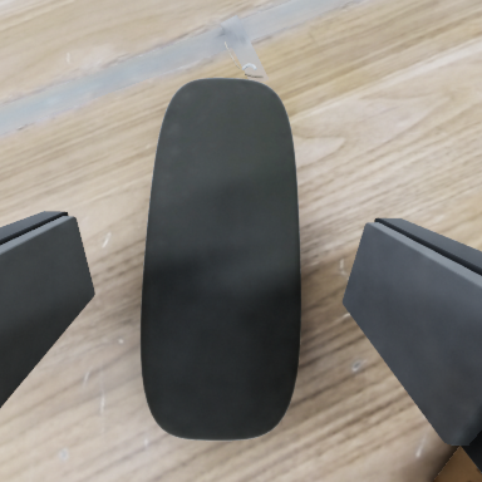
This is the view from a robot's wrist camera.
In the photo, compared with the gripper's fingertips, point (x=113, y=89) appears higher.
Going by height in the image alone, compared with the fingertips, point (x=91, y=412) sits lower.
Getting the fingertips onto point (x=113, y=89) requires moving 7.2 centimeters to the left, 6.3 centimeters up and 11.4 centimeters forward.
